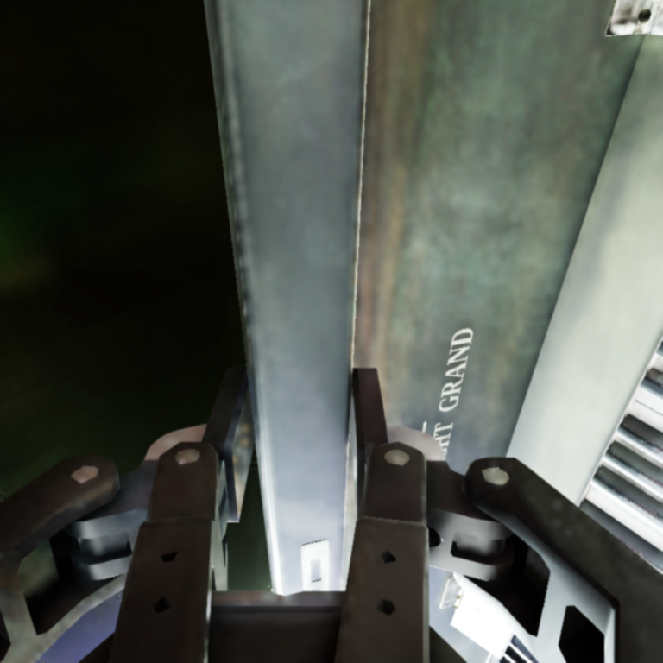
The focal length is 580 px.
Input: In the actual world, the point at (148, 74) is how far from the point at (54, 207) (centimetres)? Number only.
Output: 5.7
Input: In the actual world, the point at (629, 110) is how far from the point at (460, 179) (centimetres)? Number only.
Output: 5.6
Input: In the actual world, the point at (642, 544) is how far from the point at (389, 327) (centimetres)? Number only.
Output: 32.2
Input: ok so the point at (642, 544) and the point at (389, 327), which one is further away from the camera in this shot
Output: point at (642, 544)
Input: Report the depth value at the point at (54, 207). In centimetres, please. Number only.
Output: 20.1
Input: From the camera, how far is the point at (22, 236) (centimetres)? Number only.
Output: 19.8
Input: What's the depth to the point at (148, 74) (centimetres)? Number only.
Output: 20.3
